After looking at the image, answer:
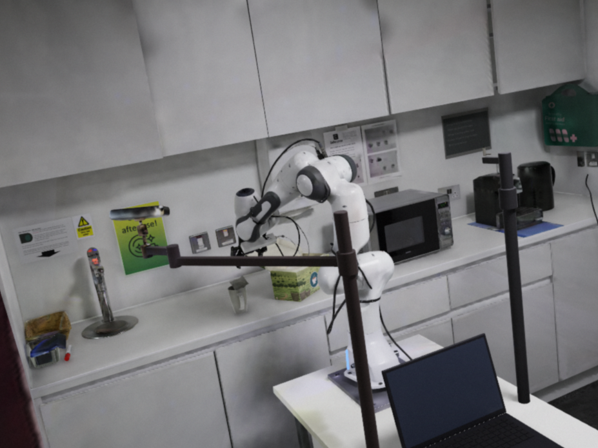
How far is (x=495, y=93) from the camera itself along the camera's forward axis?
11.069 feet

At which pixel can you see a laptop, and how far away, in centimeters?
[458, 379], 167.6 centimeters

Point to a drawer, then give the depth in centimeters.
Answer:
[460,282], 272.5 centimeters

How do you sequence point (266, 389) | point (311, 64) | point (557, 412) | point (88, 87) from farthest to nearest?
point (311, 64) → point (266, 389) → point (88, 87) → point (557, 412)

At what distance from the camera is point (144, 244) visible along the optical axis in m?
1.819

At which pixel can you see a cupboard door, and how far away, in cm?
[302, 14], 255.0 cm

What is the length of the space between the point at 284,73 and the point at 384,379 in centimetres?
142.2

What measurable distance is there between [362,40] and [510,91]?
2.738ft

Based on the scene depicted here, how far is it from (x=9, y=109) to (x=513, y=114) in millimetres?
2550

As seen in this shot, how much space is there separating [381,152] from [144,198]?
1.197m

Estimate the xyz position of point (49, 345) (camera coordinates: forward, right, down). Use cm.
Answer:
(225.3, -89.6, 43.6)

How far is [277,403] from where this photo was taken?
95.65 inches

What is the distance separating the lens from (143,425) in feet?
7.267

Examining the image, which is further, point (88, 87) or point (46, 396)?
point (88, 87)

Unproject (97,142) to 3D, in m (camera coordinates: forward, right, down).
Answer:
(2.264, -0.733, -0.295)

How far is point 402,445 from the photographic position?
1.602 metres

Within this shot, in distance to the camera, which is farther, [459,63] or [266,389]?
[459,63]

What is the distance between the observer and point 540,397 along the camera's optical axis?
310.6 centimetres

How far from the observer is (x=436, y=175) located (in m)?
3.289

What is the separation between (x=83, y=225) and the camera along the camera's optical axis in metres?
2.588

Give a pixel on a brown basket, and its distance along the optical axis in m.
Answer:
(39, 330), 2.563 m
